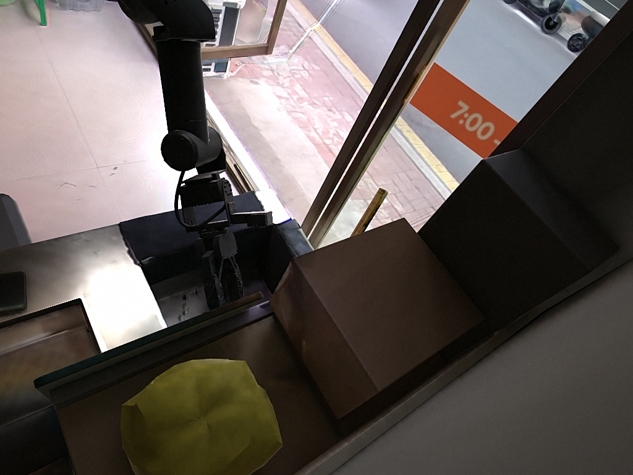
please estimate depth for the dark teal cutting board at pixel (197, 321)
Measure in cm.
Close to 46.9 cm.
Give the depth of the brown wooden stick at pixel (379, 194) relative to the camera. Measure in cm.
Approximately 137.3 cm.
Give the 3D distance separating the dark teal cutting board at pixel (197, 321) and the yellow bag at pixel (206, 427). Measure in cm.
Around 12.0 cm.
